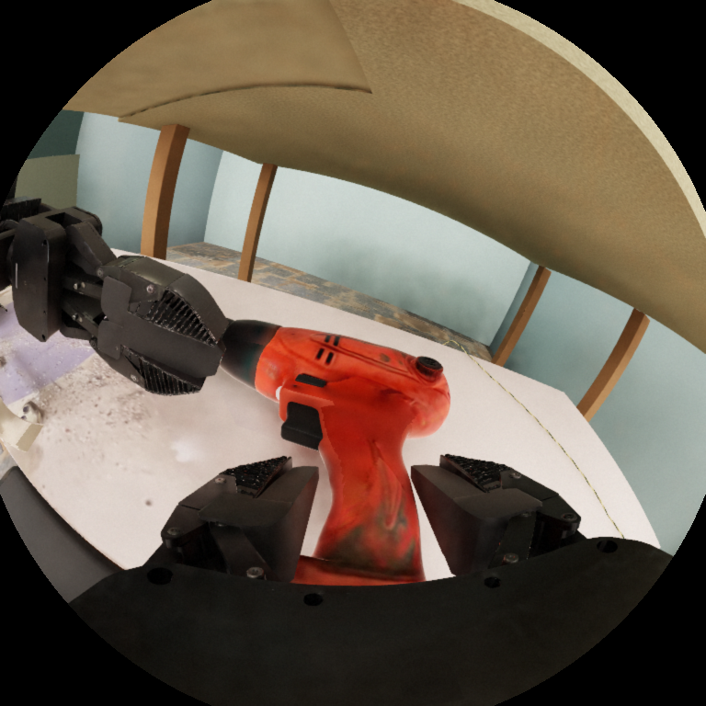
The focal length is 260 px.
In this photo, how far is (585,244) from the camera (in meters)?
0.39

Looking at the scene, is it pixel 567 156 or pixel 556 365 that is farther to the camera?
pixel 556 365

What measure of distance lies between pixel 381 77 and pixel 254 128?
450 millimetres

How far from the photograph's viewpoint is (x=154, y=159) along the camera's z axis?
406 millimetres

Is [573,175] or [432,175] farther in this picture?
[432,175]

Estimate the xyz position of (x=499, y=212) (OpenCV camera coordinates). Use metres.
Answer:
(0.406, -0.388, 0.574)

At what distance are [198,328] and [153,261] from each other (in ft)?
0.17

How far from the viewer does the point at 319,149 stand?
1.865 feet

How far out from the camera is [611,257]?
332 mm

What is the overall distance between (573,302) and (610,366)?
997mm

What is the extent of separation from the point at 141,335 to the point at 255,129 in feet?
2.07

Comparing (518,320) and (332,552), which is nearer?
(332,552)

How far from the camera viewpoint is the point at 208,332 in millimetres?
124

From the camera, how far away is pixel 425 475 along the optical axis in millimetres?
112

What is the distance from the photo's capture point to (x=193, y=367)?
14.0 centimetres

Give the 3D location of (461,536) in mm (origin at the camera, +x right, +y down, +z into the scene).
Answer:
(34, 58, 64)

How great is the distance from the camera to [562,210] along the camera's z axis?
0.31 meters
